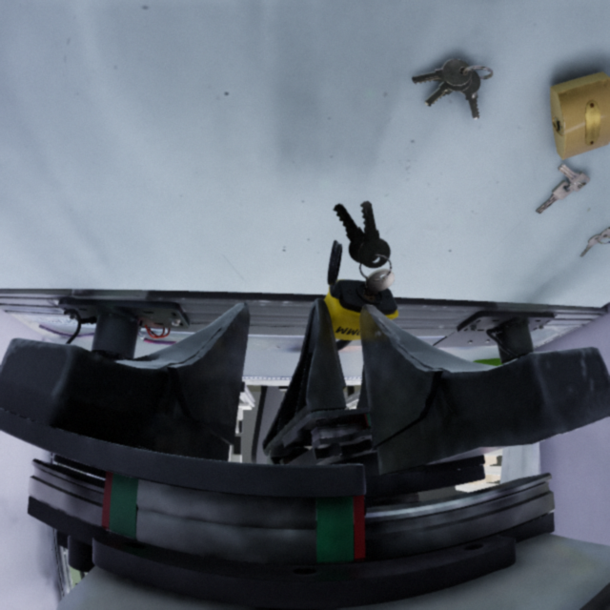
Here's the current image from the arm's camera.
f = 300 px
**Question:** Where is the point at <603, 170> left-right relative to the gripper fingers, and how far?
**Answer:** Right: 24.4 cm

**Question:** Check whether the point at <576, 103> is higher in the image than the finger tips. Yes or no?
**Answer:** Yes

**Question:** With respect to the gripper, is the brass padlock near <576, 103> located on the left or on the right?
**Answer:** Right

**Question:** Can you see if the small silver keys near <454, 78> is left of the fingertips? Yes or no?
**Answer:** No

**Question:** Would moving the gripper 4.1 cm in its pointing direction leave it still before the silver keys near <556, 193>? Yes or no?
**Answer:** Yes

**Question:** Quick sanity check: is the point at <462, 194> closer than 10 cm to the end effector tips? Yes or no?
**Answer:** No

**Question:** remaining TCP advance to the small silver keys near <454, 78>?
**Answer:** About 7.5 cm

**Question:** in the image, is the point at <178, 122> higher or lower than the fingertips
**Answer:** Higher

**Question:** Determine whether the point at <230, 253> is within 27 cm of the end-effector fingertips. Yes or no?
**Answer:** Yes

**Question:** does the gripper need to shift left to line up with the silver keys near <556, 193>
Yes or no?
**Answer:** No

